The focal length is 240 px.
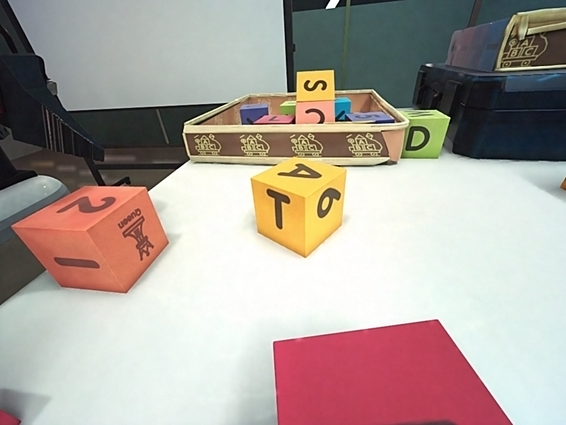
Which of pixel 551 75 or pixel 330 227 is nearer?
pixel 330 227

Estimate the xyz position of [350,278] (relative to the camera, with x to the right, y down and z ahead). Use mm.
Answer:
(42, 41, 148)

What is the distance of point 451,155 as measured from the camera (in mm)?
305

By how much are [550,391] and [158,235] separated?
22.2cm

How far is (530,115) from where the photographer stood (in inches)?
9.86

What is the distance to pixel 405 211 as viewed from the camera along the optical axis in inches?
8.12

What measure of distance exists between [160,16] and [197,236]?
157.1 cm

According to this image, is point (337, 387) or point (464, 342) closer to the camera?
point (337, 387)

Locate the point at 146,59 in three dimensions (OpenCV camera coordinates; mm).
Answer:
(-775, -869, 1349)

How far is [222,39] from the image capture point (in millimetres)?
1248

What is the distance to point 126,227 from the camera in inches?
5.81

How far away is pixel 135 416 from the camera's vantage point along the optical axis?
0.314ft

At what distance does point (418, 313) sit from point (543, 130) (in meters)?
0.282

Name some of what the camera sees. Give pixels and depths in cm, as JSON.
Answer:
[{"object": "yellow letter block", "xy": [292, 208], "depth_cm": 15.1}, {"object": "patterned box", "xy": [536, 36], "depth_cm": 25.5}, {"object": "orange letter block", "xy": [69, 244], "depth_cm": 13.1}]

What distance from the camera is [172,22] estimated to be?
1237 millimetres

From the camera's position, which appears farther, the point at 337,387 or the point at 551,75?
the point at 551,75

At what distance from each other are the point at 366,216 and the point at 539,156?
239mm

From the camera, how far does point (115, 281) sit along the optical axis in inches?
5.66
